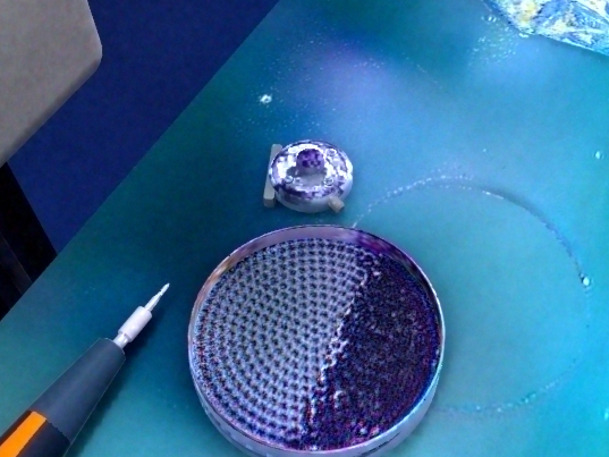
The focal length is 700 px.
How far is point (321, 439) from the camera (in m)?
0.322
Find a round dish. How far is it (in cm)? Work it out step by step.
Location: (348, 306)
Edges: (188, 348), (444, 348)
Size in pixels = 444 - 188 = 256 px
Real size ≈ 12.9 cm
Distance = focal length × real size / size in pixels = 700 × 12.9 / 256 = 35.3 cm
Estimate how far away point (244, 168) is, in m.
0.447
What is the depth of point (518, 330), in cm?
37.0
